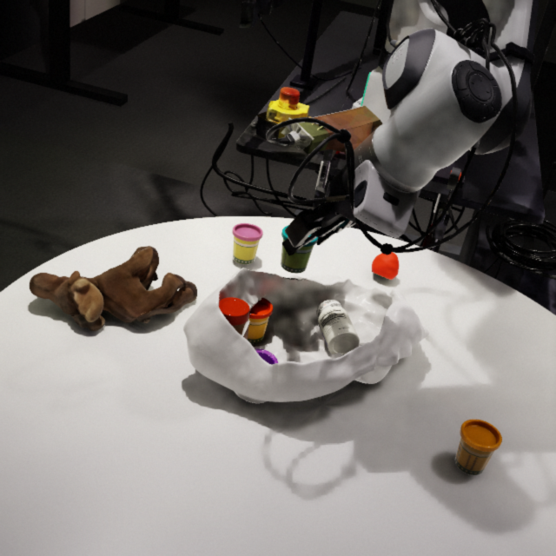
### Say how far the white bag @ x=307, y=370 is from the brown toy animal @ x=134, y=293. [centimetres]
30.1 centimeters

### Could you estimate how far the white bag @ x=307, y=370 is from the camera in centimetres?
94.9 centimeters

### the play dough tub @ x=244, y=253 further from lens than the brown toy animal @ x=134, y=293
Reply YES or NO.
YES

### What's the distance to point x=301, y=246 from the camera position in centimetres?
102.9 centimeters

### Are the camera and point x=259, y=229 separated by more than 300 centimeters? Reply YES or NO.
NO

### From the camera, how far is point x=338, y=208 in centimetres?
95.3 centimeters

